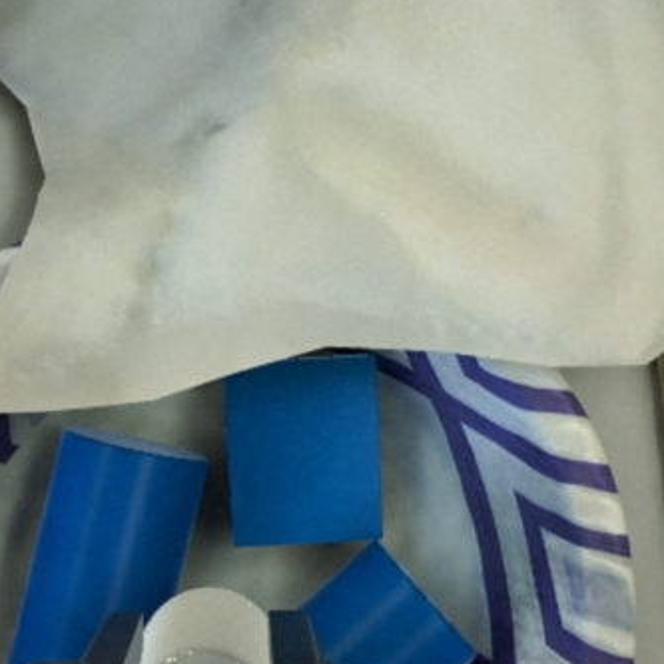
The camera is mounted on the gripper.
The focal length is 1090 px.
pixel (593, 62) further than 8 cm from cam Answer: yes
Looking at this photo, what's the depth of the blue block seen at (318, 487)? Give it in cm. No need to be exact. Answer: ~21 cm
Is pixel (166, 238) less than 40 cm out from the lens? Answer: yes
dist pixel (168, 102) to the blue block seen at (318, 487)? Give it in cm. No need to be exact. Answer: ~8 cm
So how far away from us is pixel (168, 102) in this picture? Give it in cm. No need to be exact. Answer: ~21 cm
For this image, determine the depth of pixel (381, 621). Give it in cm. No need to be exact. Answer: ~20 cm
